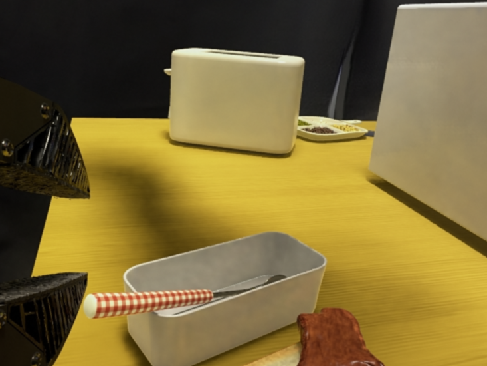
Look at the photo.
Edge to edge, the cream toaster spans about 9 inches.
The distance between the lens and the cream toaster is 30 inches.
